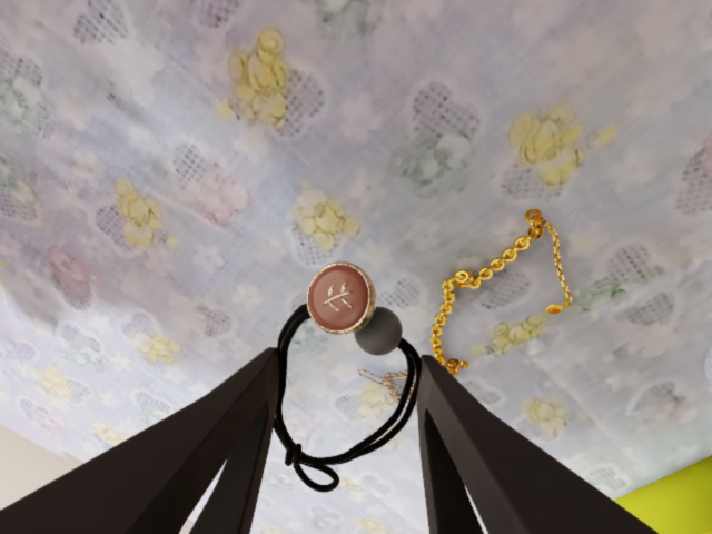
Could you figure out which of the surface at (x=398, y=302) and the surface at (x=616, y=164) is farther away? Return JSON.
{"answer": "surface at (x=398, y=302)"}
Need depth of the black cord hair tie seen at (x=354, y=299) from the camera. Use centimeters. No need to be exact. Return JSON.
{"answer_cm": 9}
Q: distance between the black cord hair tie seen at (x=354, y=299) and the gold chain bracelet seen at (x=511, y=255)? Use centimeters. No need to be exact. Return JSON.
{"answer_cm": 10}
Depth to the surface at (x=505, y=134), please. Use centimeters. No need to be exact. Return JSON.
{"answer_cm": 14}
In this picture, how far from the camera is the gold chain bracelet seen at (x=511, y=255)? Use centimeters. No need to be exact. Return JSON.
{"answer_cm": 16}
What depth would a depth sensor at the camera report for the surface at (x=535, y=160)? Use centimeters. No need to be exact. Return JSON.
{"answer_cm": 15}
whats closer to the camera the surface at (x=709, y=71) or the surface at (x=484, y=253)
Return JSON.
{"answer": "surface at (x=709, y=71)"}
